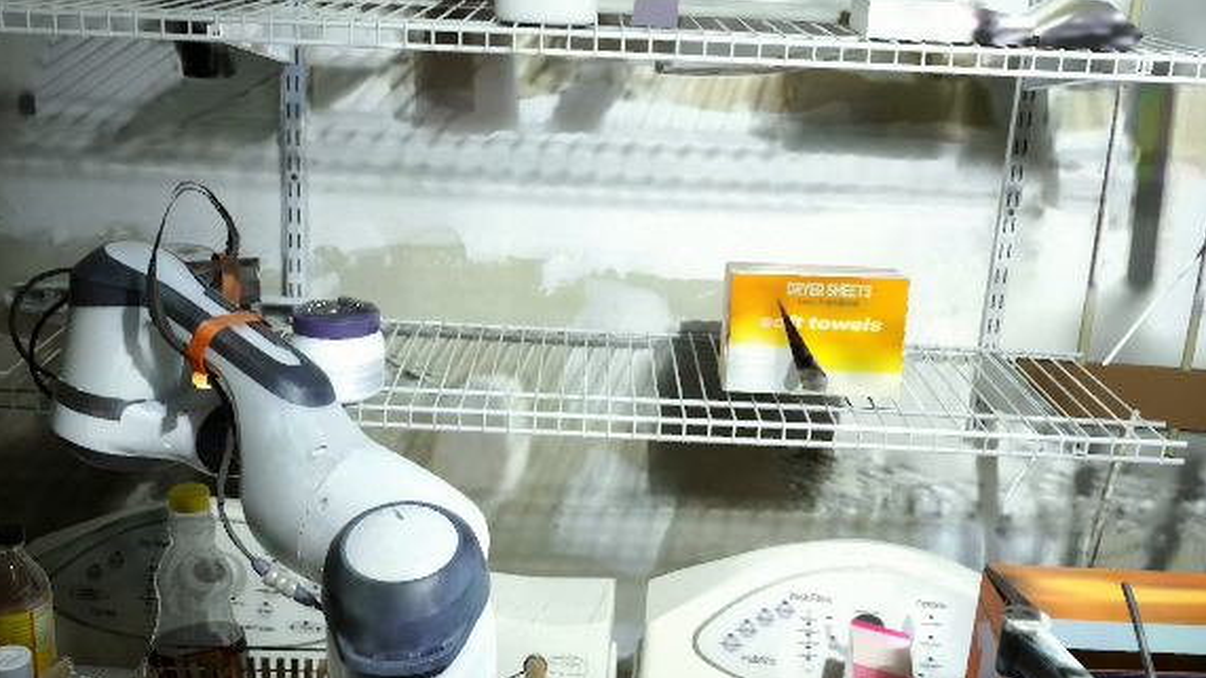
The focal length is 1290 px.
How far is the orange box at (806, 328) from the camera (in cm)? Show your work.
Actual size ≈ 18.4 cm
Edges: (722, 325), (905, 333)
Size in pixels = sqrt((905 - 722)^2 + (333 - 325)^2) = 183 px
Distance from the camera = focal length * actual size / size in pixels = 1290 * 18.4 / 183 = 129.7 cm
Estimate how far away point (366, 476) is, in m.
0.908
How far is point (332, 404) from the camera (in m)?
0.971
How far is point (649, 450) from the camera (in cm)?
167.2
